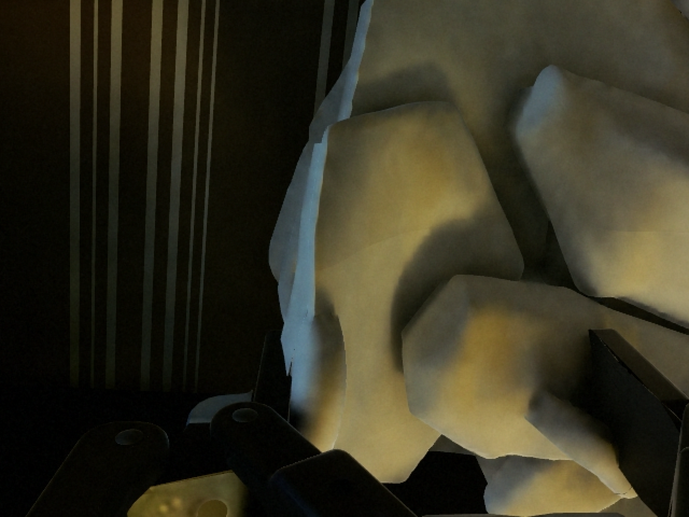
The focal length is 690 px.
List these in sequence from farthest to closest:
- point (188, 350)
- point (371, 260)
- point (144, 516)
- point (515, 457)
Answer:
point (188, 350) → point (515, 457) → point (371, 260) → point (144, 516)

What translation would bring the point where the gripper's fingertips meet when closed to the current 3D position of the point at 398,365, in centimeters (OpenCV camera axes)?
(-0.9, 0.3, -0.3)

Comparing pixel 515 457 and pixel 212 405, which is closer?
pixel 212 405

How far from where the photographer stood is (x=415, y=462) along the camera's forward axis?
0.185 m

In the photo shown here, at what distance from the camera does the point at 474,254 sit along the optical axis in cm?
17.4

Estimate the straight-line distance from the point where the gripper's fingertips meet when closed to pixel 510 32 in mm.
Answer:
89

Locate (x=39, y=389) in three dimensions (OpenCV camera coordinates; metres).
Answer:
(-0.124, 0.053, 0.280)

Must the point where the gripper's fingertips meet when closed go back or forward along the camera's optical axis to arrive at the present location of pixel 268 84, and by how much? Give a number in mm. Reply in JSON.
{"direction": "forward", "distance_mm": 87}

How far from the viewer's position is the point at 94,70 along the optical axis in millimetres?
250

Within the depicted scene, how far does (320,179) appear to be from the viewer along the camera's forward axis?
5.38 inches

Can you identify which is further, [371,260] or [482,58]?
[482,58]

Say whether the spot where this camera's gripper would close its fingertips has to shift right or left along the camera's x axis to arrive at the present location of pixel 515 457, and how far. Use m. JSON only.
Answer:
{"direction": "right", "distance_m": 0.022}

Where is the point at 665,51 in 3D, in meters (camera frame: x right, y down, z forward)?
(0.090, -0.058, 0.195)

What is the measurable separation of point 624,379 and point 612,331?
0.020 m

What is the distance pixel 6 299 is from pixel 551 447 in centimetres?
21.2

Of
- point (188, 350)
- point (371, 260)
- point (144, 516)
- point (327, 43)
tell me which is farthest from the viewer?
point (188, 350)

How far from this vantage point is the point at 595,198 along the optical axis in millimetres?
165

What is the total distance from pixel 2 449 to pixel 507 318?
0.598 ft

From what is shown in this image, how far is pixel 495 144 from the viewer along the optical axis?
0.620ft

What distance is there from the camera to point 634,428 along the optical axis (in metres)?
0.139

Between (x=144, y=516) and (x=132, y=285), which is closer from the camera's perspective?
(x=144, y=516)

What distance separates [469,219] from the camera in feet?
0.561

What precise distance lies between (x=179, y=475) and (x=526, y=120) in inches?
4.48

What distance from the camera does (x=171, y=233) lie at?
0.271 m

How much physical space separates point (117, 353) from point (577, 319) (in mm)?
191

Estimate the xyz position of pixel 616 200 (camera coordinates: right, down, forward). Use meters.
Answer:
(0.064, -0.014, 0.163)

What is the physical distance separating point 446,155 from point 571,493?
0.091 m
